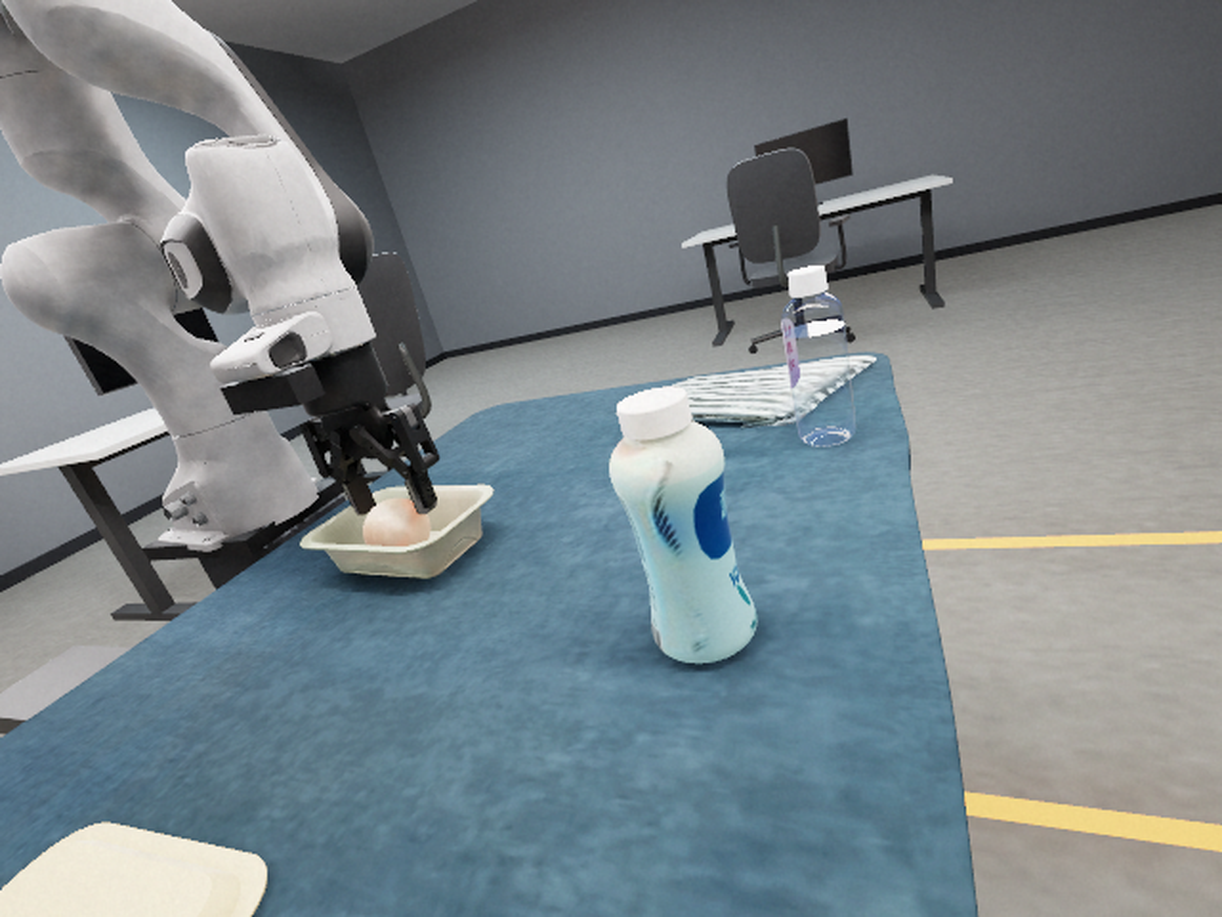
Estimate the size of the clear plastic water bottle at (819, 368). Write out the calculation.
Actual span ≈ 15.0 cm
Endpoints: (809, 296), (830, 445)
Apparent span = √((830 − 809)² + (445 − 296)²) = 150 px
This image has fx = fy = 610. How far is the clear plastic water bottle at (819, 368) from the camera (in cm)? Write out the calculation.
Distance from the camera = focal length × actual span ÷ apparent span = 610 × 15.0 ÷ 150 = 61.0 cm
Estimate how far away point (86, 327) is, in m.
0.654
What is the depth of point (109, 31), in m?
0.503
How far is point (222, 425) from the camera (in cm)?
75.5
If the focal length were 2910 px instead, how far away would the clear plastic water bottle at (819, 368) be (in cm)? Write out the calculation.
Distance from the camera = focal length × actual span ÷ apparent span = 2910 × 15.0 ÷ 150 = 291.0 cm
